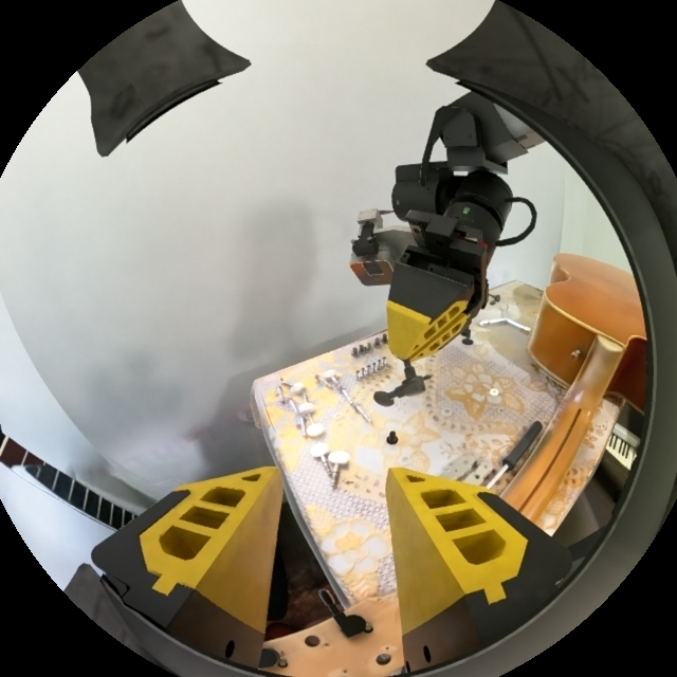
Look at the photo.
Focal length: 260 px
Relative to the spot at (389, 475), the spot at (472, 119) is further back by 5.0cm.
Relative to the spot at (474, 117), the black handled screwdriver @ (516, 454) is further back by 7.5cm.
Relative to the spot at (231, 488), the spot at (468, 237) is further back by 8.6cm.
